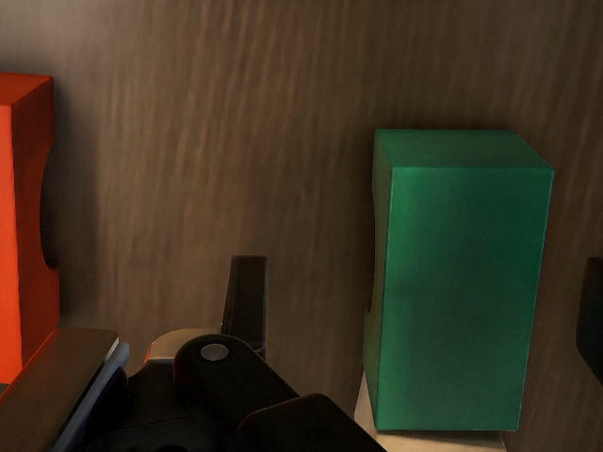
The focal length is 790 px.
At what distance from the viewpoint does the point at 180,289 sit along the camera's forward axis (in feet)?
0.62

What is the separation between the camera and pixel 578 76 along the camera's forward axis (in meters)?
0.17

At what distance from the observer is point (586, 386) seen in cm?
20.1

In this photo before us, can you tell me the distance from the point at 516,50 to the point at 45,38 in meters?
0.10

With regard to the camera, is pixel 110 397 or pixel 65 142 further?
pixel 65 142

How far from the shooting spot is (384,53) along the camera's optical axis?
17.0 centimetres

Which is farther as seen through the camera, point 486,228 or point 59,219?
point 59,219

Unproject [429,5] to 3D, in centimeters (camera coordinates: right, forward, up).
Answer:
(2.7, 16.7, 4.6)

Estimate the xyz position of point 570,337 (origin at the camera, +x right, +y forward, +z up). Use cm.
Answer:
(6.6, 19.6, -2.7)

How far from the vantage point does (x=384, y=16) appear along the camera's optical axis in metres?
0.17

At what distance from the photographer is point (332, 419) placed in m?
0.09

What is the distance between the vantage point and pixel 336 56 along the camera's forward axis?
0.558 ft

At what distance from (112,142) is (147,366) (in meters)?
0.07

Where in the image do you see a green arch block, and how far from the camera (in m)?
(447, 282), 0.157 m

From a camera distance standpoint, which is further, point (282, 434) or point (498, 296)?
point (498, 296)

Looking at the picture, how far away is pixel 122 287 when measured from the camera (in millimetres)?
189

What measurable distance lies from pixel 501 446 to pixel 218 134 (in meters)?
0.09
